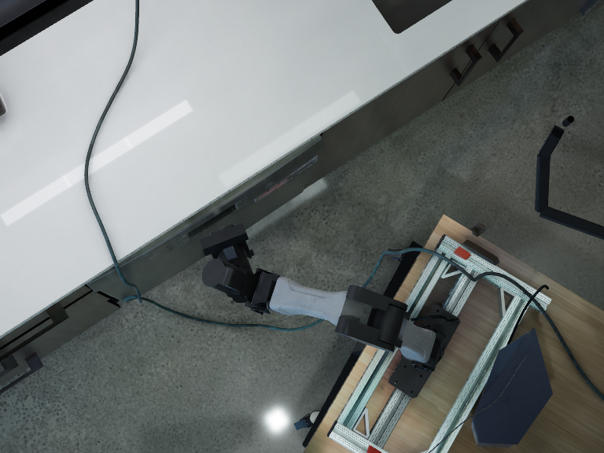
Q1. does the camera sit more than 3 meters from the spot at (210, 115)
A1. No.

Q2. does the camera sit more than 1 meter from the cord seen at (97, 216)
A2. Yes.

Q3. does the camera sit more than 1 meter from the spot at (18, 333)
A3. Yes.

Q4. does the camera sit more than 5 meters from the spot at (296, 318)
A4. No.

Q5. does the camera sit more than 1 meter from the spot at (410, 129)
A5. Yes.

